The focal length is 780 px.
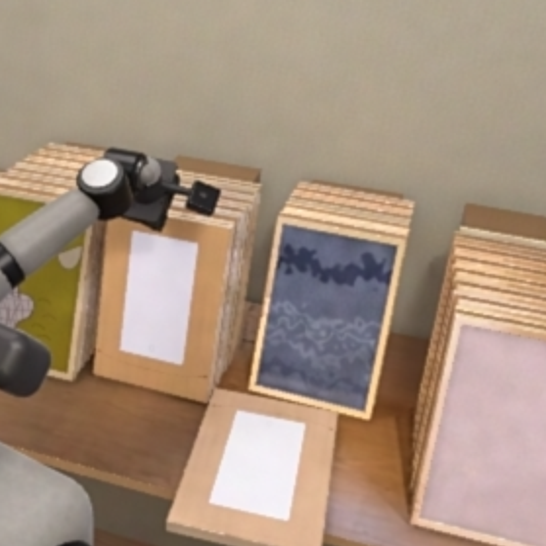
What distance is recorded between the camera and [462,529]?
1126 mm

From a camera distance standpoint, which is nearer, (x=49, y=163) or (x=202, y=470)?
(x=202, y=470)

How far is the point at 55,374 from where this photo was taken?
51.97 inches

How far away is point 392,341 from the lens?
1.55 meters

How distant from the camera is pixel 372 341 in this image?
4.284 feet

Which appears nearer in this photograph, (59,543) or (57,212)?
(59,543)

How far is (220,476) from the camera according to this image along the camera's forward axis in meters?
1.15

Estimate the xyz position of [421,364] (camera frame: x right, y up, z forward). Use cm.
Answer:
(27.2, -16.9, 149.5)

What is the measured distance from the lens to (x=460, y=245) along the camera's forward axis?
1.26 m

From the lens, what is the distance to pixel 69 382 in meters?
1.32

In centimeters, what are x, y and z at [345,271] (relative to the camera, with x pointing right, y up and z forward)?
(11.5, 0.4, 129.4)

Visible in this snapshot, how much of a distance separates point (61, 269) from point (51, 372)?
181mm

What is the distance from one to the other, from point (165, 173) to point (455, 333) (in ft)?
1.52

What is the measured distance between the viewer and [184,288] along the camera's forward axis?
1266 millimetres

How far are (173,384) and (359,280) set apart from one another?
355 millimetres

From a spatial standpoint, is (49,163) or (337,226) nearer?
(337,226)

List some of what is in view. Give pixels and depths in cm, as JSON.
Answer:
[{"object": "blue framed artwork", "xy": [310, 353], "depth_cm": 133.0}, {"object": "pink framed artwork", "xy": [527, 396], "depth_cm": 107.9}]

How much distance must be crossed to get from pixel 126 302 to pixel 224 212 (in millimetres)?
223
